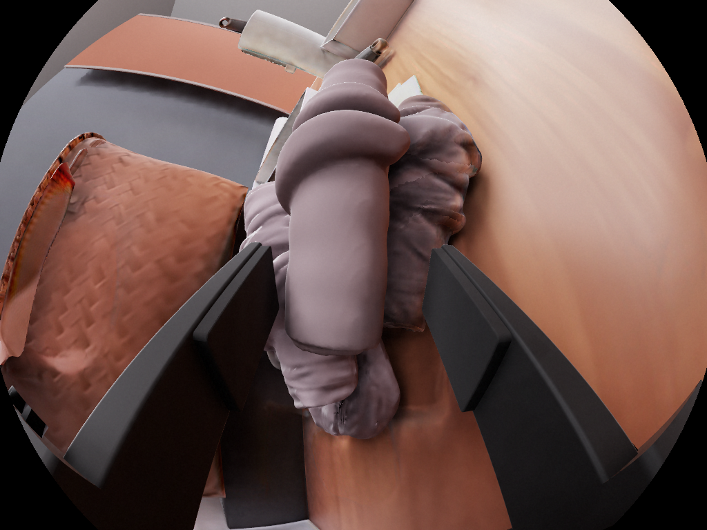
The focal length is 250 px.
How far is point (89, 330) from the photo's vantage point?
88 millimetres

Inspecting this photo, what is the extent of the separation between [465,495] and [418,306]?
3.55 inches

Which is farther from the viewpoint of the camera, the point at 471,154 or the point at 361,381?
the point at 361,381

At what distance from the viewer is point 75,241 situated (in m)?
0.09

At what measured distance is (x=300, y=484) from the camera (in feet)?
0.57

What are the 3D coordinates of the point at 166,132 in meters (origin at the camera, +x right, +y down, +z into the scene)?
(-0.667, -0.473, 0.641)

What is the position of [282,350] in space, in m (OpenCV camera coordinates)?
(-0.031, 0.038, 0.105)

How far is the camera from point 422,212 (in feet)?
0.31

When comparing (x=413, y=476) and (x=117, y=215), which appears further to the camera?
(x=117, y=215)

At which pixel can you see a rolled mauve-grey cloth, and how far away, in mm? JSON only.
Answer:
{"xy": [348, 104], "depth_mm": 66}

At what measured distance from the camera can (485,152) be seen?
4.02 inches

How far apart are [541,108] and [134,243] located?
0.23m

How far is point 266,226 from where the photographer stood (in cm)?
11.2

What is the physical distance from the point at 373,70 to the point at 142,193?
6.74 inches

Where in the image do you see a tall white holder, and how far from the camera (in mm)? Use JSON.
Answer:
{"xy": [278, 43], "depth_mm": 249}

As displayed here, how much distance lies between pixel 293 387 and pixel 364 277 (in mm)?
74

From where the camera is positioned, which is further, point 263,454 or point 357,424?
point 263,454

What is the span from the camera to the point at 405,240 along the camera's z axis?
0.325 ft

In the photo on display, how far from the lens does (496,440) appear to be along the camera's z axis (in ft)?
0.11
